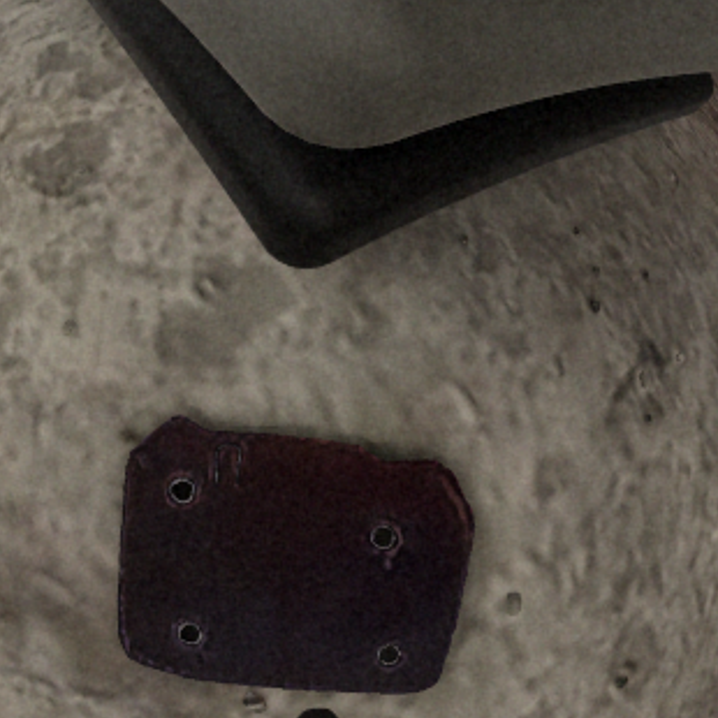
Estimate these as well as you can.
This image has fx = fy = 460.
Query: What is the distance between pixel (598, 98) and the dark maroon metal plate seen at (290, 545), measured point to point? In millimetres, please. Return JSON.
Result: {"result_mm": 326}
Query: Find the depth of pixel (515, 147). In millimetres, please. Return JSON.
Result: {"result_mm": 211}
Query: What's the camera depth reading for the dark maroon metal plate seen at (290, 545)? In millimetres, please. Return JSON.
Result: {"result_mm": 235}
